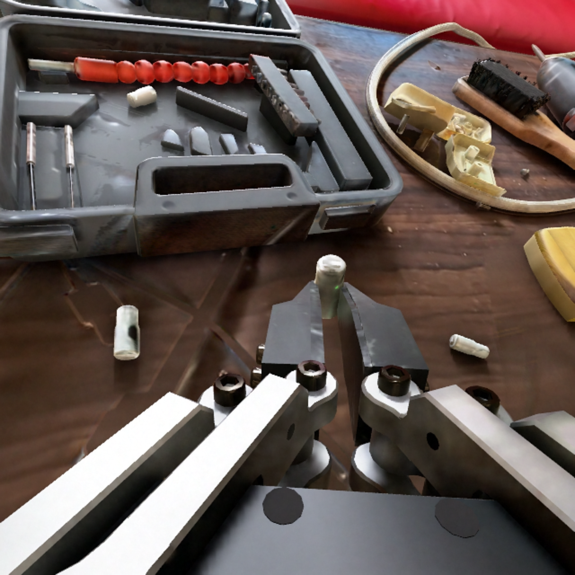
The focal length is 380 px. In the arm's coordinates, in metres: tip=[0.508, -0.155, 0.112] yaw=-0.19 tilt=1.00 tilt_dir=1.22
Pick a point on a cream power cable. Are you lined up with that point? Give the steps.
Cream power cable: pixel (528, 208)
Going straight down, the gripper lands at: (286, 354)
Gap right in the image ~ 0.176 m
Gap up in the image ~ 0.143 m
Image right, in the arm's axes = (cos(yaw), sin(yaw)) = (cos(-0.19), sin(-0.19)) = (0.982, -0.189)
Image up, in the arm's axes = (-sin(yaw), cos(yaw)) = (0.189, 0.982)
Move = gap right * image right + gap up * image up = 0.176 * (0.982, -0.189) + 0.143 * (0.189, 0.982) = (0.200, 0.107) m
Goal = tip + move = (0.508, -0.155) + (0.200, 0.107) = (0.708, -0.048) m
Distance to move = sqrt(0.200**2 + 0.107**2) = 0.227 m
Lined up (within 0.02 m)? 0.227 >= 0.02, so no
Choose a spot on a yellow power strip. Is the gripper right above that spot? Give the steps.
Yellow power strip: pixel (562, 279)
Going straight down, the gripper lands at: (286, 354)
Gap right in the image ~ 0.168 m
Gap up in the image ~ 0.070 m
Image right, in the arm's axes = (cos(yaw), sin(yaw)) = (cos(-0.19), sin(-0.19)) = (0.982, -0.189)
Image up, in the arm's axes = (-sin(yaw), cos(yaw)) = (0.189, 0.982)
Move = gap right * image right + gap up * image up = 0.168 * (0.982, -0.189) + 0.070 * (0.189, 0.982) = (0.178, 0.037) m
Goal = tip + move = (0.508, -0.155) + (0.178, 0.037) = (0.686, -0.118) m
Distance to move = sqrt(0.178**2 + 0.037**2) = 0.182 m
Lined up (within 0.02 m)? 0.182 >= 0.02, so no
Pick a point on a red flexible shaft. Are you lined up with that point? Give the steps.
Red flexible shaft: pixel (106, 67)
Going straight down, the gripper lands at: (286, 354)
Gap right in the image ~ -0.132 m
Gap up in the image ~ 0.171 m
Image right, in the arm's axes = (cos(yaw), sin(yaw)) = (cos(-0.19), sin(-0.19)) = (0.982, -0.189)
Image up, in the arm's axes = (-sin(yaw), cos(yaw)) = (0.189, 0.982)
Move = gap right * image right + gap up * image up = -0.132 * (0.982, -0.189) + 0.171 * (0.189, 0.982) = (-0.097, 0.193) m
Goal = tip + move = (0.508, -0.155) + (-0.097, 0.193) = (0.411, 0.038) m
Distance to move = sqrt((-0.097)**2 + 0.193**2) = 0.216 m
Lined up (within 0.02 m)? 0.216 >= 0.02, so no
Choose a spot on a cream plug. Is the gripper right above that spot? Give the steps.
Cream plug: pixel (407, 101)
Going straight down, the gripper lands at: (286, 354)
Gap right in the image ~ 0.072 m
Gap up in the image ~ 0.198 m
Image right, in the arm's axes = (cos(yaw), sin(yaw)) = (cos(-0.19), sin(-0.19)) = (0.982, -0.189)
Image up, in the arm's axes = (-sin(yaw), cos(yaw)) = (0.189, 0.982)
Move = gap right * image right + gap up * image up = 0.072 * (0.982, -0.189) + 0.198 * (0.189, 0.982) = (0.108, 0.181) m
Goal = tip + move = (0.508, -0.155) + (0.108, 0.181) = (0.616, 0.026) m
Distance to move = sqrt(0.108**2 + 0.181**2) = 0.211 m
Lined up (within 0.02 m)? 0.211 >= 0.02, so no
